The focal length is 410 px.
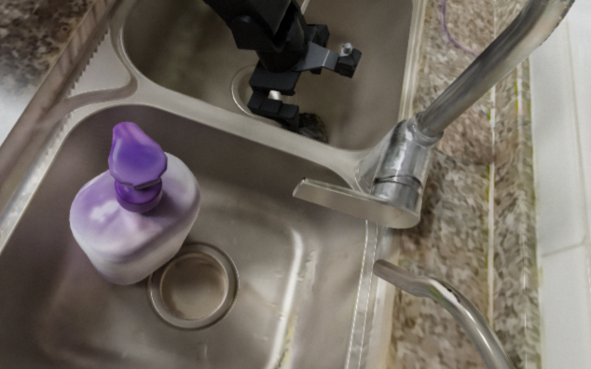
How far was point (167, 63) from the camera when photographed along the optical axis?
2.136ft

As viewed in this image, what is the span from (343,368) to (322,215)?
19.8 centimetres

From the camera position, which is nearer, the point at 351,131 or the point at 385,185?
the point at 385,185

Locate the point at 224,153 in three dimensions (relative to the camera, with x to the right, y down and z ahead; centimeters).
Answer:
(-8.6, -3.8, 49.7)

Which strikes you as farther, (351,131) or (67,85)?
(351,131)

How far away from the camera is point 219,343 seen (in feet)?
1.680

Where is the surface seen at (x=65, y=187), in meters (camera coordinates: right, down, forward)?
(-0.243, 0.003, 0.435)

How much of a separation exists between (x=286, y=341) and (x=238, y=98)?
0.391 m

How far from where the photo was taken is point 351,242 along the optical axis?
0.479m

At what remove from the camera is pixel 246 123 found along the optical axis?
0.467m

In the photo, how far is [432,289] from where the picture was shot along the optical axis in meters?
0.179

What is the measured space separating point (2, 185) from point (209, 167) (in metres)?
0.227

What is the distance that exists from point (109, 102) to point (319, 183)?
249 millimetres

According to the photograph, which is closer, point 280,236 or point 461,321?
point 461,321

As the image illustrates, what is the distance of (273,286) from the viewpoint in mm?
552

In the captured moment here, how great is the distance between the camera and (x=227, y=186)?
22.24 inches

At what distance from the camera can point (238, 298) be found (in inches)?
21.36
